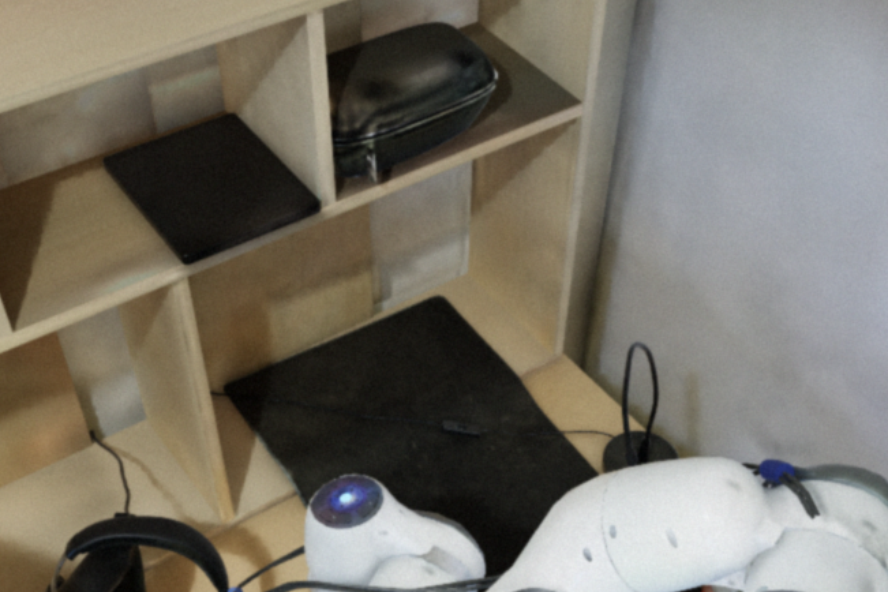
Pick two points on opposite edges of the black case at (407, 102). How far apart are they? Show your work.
True size ≈ 14.5 cm
Edges: (384, 34), (425, 151)
Size in the image = √((425 - 384)² + (151 - 34)²) = 124 px
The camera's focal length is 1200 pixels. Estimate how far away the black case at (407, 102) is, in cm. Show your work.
Distance from the camera = focal length · true size / size in the image = 1200 · 14.5 / 124 = 140.3 cm
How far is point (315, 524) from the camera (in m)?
1.13
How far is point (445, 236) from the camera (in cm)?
203.2
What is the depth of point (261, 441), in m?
1.79
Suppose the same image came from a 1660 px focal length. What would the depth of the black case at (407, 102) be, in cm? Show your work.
Distance from the camera = focal length · true size / size in the image = 1660 · 14.5 / 124 = 194.1 cm
